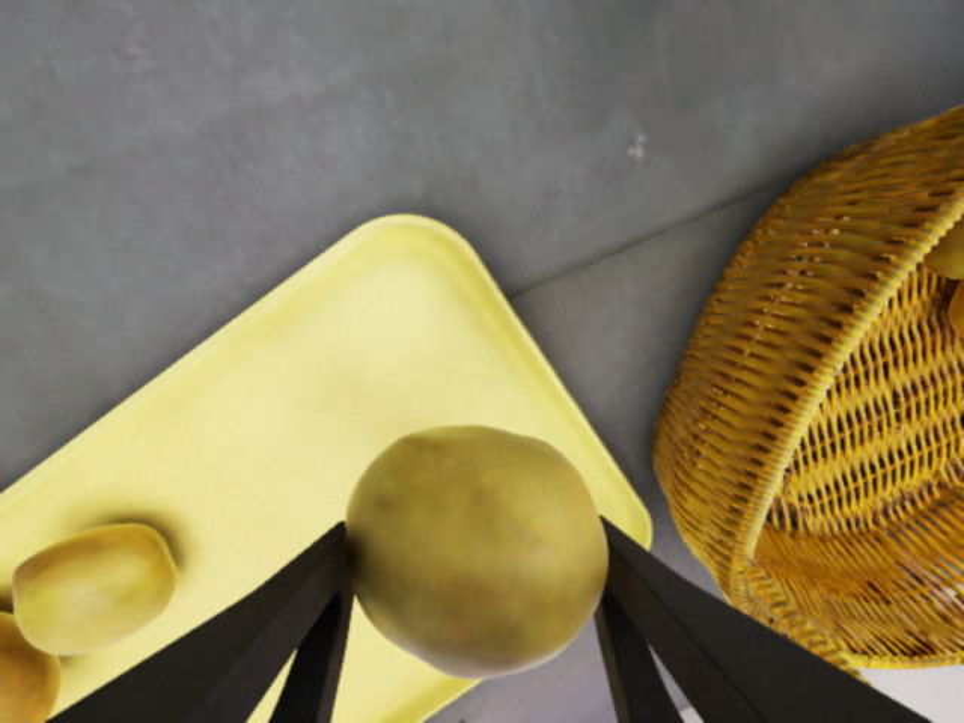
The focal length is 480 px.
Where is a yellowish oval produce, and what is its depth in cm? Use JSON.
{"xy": [520, 546], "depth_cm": 7.3}
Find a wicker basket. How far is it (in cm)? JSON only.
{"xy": [777, 389], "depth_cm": 16.4}
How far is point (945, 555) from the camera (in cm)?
25.9
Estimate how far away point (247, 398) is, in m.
0.202
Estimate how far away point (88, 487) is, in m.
0.201
